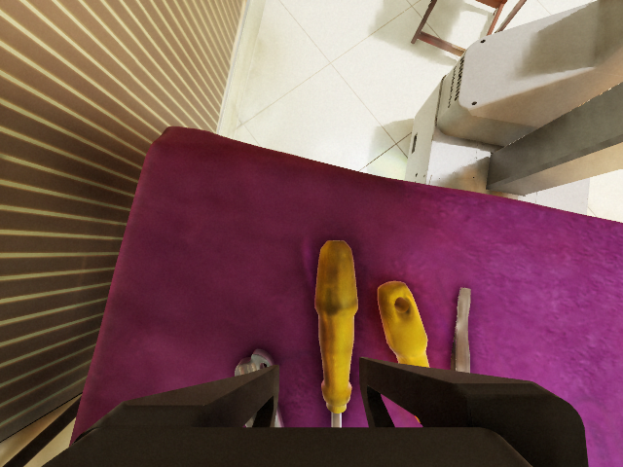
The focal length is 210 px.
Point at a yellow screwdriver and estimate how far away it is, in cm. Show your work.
Position in the image: (409, 339)
Edges: (384, 330), (421, 320)
Apparent size = √((421 − 384)² + (330 − 320)²) = 38 px
Real size ≈ 2.2 cm
Depth = focal length × real size / apparent size = 210 × 2.2 / 38 = 12.2 cm
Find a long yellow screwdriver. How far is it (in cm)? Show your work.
Position in the image: (342, 312)
Edges: (319, 333), (354, 333)
Apparent size = 354 − 319 = 35 px
Real size ≈ 2.0 cm
Depth = focal length × real size / apparent size = 210 × 2.0 / 35 = 12.0 cm
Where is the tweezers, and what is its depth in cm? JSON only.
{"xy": [458, 358], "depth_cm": 13.6}
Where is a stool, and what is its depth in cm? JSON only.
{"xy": [449, 49], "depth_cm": 92.4}
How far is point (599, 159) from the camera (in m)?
0.433
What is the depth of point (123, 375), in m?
0.143
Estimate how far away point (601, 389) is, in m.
0.140
